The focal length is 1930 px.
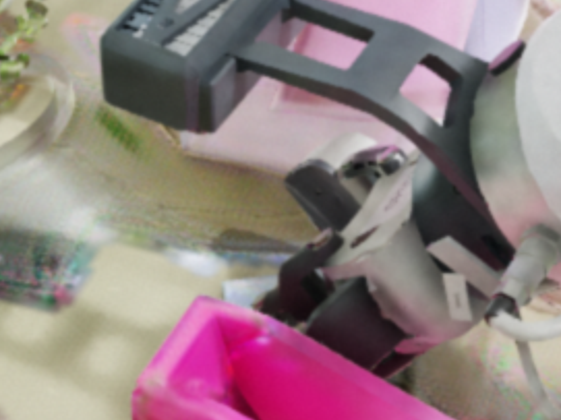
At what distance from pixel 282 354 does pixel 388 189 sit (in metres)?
0.07

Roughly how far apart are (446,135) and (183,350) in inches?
3.86

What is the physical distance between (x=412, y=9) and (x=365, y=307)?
4.95 inches

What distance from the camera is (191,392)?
0.56m

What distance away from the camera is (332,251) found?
59.5cm

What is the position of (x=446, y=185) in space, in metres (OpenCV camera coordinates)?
(0.047, -0.007, 0.557)

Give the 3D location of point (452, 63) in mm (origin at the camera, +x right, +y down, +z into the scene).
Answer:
(48, -41, 547)

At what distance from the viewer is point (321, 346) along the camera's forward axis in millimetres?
567

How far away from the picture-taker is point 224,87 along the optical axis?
1.808 ft

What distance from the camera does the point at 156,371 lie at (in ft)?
1.80

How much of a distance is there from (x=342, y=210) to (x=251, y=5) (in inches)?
5.26

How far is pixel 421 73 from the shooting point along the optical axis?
67.3 cm

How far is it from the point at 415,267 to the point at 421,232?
0.01 m

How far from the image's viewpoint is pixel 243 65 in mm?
551

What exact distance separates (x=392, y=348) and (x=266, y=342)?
4.3cm

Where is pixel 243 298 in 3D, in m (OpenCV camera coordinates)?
(-0.013, 0.031, 0.677)

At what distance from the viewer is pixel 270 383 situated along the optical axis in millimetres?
579

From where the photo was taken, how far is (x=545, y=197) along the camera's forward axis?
20.09 inches
